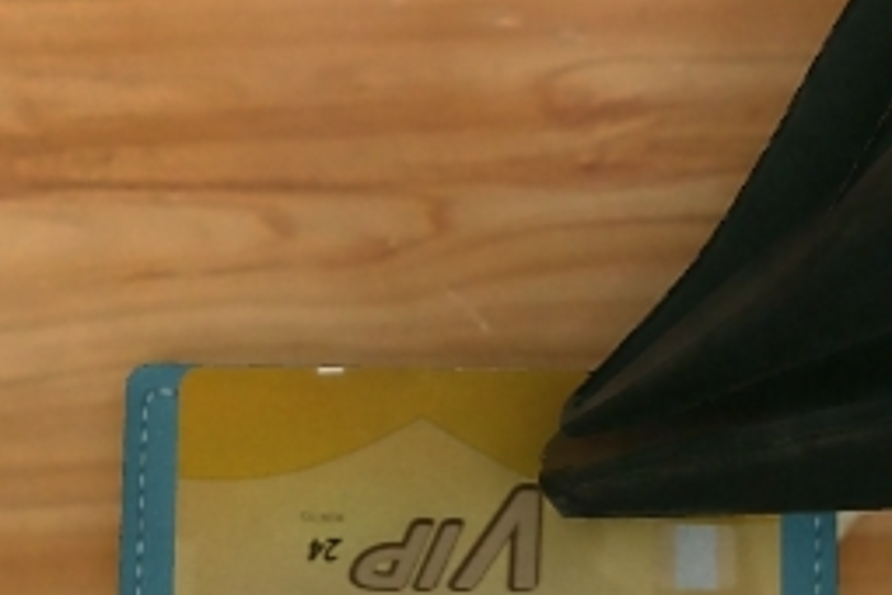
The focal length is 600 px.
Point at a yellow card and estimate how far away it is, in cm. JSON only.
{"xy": [327, 498], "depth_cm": 8.6}
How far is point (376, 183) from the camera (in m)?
0.093
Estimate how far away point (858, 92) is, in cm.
7.0
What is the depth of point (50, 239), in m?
0.093
